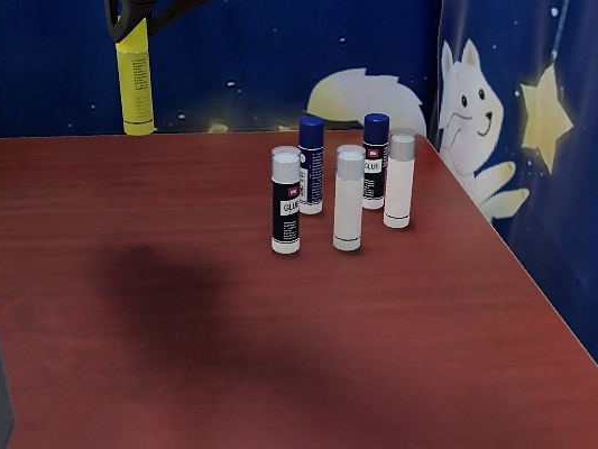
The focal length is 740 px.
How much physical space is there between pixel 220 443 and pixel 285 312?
149 millimetres

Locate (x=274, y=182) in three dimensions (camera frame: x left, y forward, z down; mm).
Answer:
(21, 639, -37)

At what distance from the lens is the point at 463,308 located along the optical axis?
1.938 feet

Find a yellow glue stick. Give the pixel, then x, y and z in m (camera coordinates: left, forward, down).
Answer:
[131, 71], at (0.134, 0.593, -0.123)

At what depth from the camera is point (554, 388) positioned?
1.650 ft

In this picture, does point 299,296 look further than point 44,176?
No

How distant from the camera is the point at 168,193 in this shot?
0.777 meters

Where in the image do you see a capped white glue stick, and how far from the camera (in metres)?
[398, 185], 0.693 metres

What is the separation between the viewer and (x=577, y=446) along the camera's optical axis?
0.455 m

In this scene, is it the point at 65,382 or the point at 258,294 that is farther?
the point at 258,294

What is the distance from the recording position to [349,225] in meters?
0.660

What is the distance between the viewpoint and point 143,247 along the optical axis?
0.673m

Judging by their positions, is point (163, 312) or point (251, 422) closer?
point (251, 422)

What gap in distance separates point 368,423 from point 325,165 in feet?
1.408

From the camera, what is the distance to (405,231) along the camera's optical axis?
0.707 meters

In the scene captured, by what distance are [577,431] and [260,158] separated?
50.4cm

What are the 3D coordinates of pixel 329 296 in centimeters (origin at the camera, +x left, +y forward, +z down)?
(-2.5, 60.3, 5.9)

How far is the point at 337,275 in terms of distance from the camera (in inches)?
24.93

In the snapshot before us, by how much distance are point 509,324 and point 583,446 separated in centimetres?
13.1
